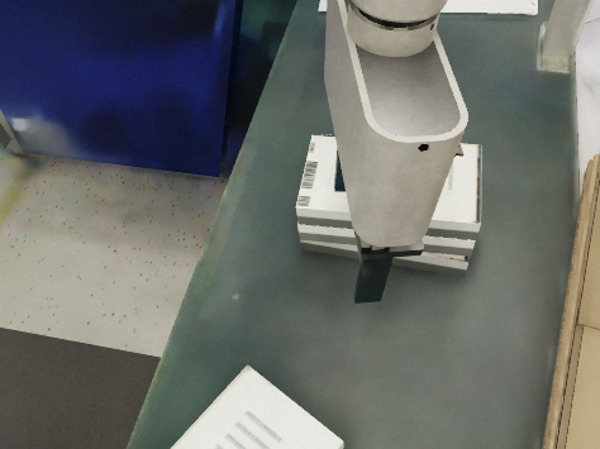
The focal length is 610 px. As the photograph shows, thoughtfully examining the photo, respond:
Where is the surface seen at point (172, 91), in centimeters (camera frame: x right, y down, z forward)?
(-26.7, -27.9, 129.7)

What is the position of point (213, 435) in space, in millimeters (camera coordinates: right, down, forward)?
(-58, 142, 413)

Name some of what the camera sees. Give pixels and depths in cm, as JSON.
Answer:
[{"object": "metal post", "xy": [570, 9], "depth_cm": 66.4}]

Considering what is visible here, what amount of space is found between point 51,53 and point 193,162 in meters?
0.377

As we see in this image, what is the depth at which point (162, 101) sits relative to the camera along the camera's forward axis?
1327 millimetres

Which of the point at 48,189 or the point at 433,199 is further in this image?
the point at 48,189

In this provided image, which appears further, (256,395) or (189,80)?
(189,80)

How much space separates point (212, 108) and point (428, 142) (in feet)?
3.545

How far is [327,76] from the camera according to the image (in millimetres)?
409

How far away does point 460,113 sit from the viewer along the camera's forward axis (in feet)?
0.939

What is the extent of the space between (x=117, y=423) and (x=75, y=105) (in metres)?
0.820

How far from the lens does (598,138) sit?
2.075 feet

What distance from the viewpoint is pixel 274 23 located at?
1.150m

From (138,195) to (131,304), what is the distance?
0.297m

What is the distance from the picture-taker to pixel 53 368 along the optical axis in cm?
90.0

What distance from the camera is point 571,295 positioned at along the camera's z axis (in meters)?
0.508

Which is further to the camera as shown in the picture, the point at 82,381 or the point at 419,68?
the point at 82,381

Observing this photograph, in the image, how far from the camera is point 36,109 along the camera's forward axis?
144.4 centimetres
